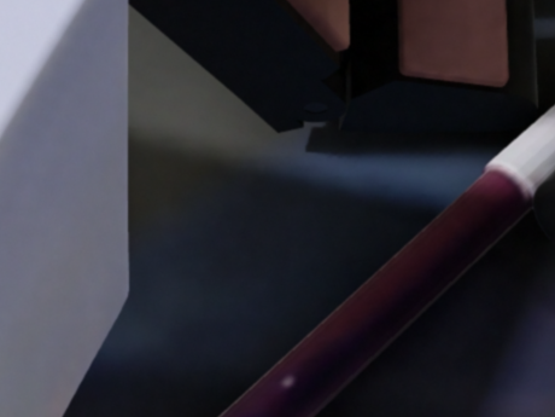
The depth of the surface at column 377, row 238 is five hundred eight millimetres.
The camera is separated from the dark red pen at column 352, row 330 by four hundred seventy-six millimetres.
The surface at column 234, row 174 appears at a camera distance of five hundred twenty-two millimetres.
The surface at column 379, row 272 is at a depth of four hundred eighty-five millimetres.
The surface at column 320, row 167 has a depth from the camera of five hundred twenty-two millimetres.
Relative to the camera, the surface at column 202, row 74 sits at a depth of five hundred forty-two millimetres.
